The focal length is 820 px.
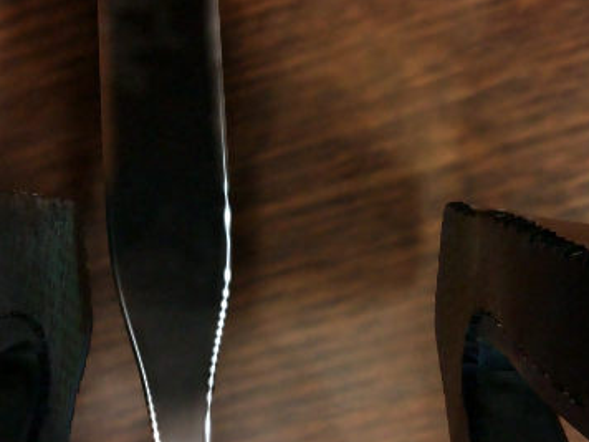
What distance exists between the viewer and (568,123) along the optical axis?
0.081m

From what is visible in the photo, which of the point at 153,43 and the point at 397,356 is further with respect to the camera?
the point at 397,356

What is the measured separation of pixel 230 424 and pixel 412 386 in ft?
0.069

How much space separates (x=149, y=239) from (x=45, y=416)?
17 millimetres

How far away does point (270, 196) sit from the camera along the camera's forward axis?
0.084 metres

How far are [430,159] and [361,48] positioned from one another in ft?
0.043

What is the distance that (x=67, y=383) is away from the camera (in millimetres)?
75

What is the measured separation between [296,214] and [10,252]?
1.25 inches

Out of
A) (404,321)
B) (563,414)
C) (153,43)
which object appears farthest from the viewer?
(404,321)

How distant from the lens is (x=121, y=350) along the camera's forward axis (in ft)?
0.297

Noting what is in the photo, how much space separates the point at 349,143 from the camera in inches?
3.24

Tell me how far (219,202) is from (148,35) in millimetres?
15

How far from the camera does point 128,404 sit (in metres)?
0.093

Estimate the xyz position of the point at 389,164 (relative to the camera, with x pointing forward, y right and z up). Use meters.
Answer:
(0.083, 0.010, 0.006)

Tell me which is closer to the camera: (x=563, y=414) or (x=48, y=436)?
(x=563, y=414)

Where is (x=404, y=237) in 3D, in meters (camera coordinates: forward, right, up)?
(0.086, 0.011, -0.002)

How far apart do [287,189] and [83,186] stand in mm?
21

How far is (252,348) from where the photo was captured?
0.296 ft

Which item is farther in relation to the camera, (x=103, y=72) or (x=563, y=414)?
(x=103, y=72)

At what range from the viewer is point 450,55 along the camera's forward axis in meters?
0.079

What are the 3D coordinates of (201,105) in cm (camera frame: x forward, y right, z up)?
(6.9, -0.8, 1.0)

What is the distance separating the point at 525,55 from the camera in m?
0.079

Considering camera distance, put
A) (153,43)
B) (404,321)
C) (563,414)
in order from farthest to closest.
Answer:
(404,321), (153,43), (563,414)
